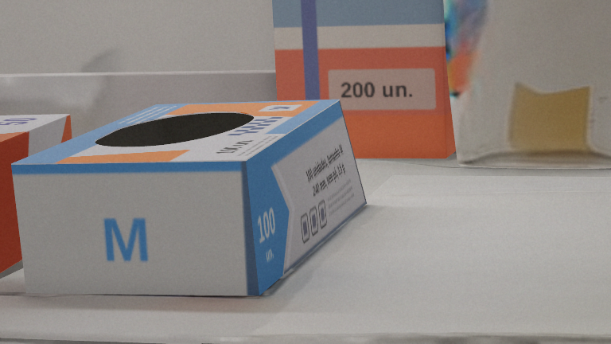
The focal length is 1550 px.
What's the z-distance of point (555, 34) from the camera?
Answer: 91.1 centimetres
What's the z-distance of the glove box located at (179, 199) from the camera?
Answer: 63.1 centimetres
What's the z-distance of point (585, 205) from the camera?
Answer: 78.3 centimetres
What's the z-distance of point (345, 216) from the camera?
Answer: 77.2 centimetres
